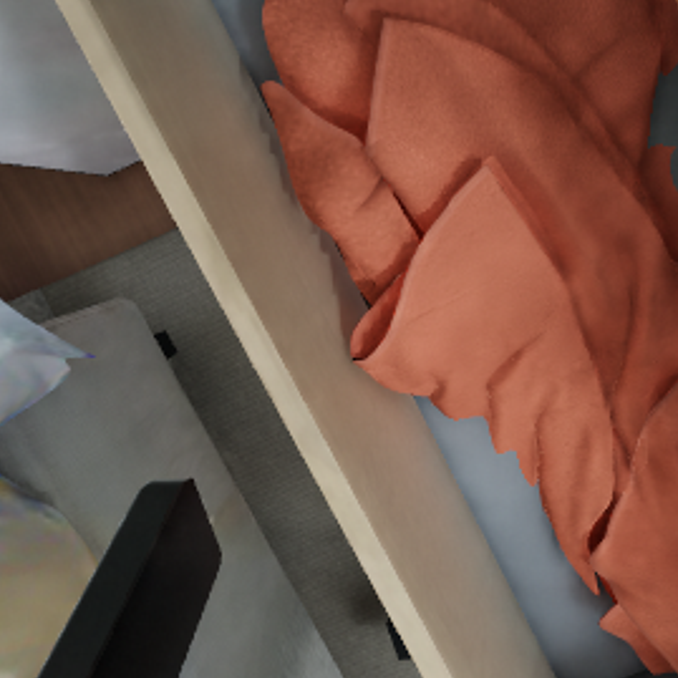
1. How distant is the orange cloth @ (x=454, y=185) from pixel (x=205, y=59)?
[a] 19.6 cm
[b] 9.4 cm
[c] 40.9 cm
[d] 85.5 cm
[a] 19.6 cm
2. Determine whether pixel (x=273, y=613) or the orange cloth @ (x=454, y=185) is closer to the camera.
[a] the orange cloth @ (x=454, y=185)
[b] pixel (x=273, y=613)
[a] the orange cloth @ (x=454, y=185)
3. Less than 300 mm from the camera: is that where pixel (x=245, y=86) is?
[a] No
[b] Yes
[a] No
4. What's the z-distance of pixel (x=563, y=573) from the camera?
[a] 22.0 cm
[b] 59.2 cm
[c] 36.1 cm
[b] 59.2 cm
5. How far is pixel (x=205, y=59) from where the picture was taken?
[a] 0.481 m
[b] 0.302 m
[a] 0.481 m
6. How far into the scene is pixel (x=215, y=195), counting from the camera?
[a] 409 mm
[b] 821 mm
[a] 409 mm
